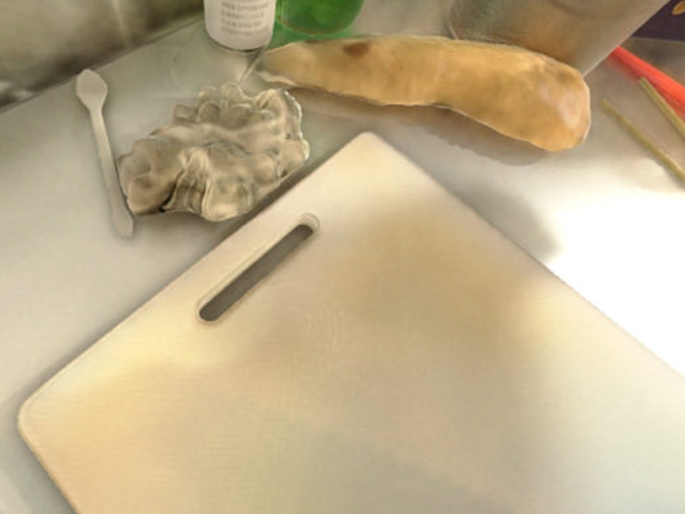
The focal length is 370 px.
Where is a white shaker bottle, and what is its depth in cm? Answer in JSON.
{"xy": [233, 0], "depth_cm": 28.8}
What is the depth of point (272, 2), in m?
0.304
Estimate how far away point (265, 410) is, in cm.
19.3
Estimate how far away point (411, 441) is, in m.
0.197
